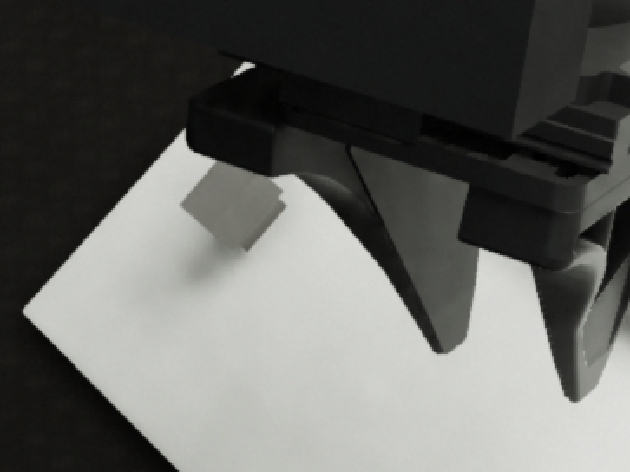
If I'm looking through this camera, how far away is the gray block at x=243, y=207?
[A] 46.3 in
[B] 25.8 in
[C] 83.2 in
B
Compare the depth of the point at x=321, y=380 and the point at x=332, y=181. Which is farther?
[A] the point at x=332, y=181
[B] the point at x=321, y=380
B
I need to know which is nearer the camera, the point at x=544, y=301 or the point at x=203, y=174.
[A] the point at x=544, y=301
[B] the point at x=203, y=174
A
